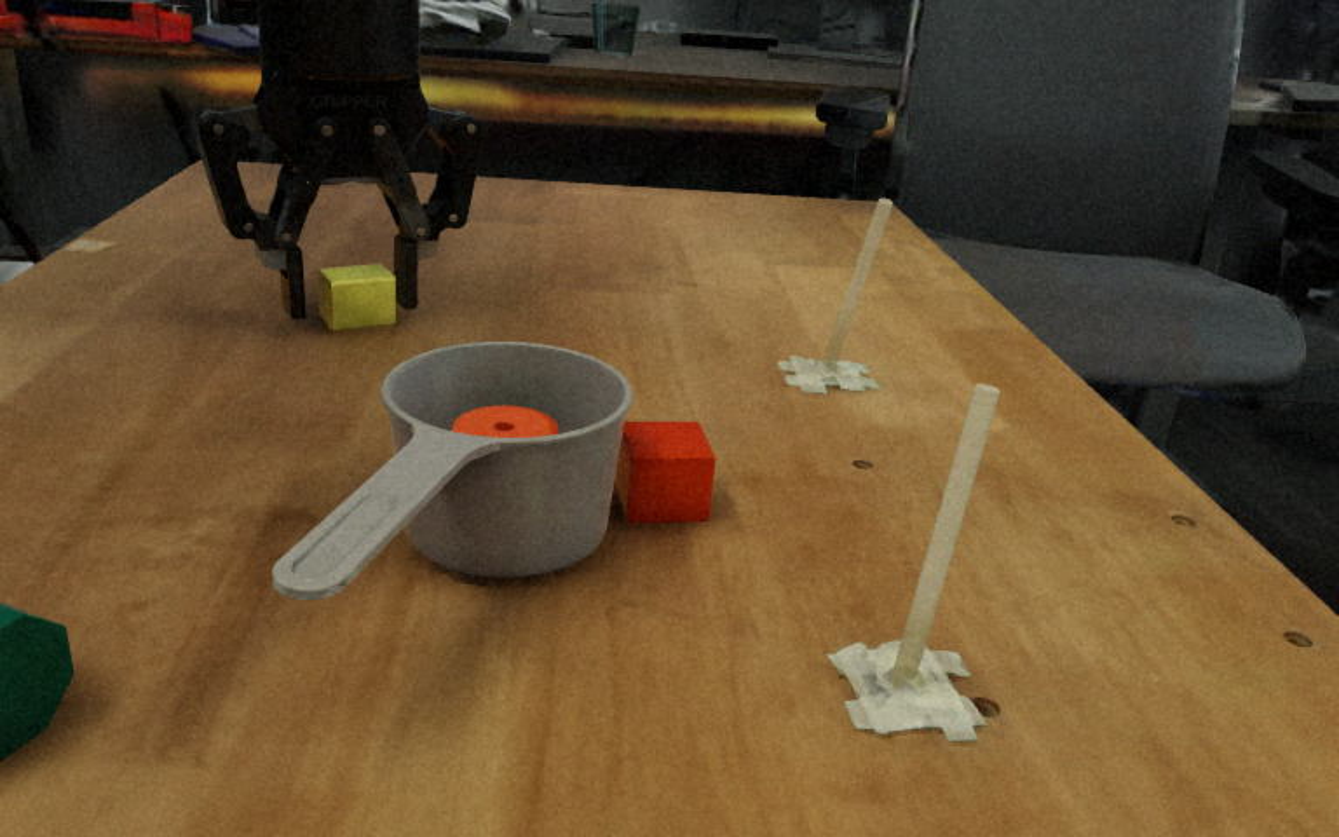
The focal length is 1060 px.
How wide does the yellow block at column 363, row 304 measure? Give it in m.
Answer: 0.042
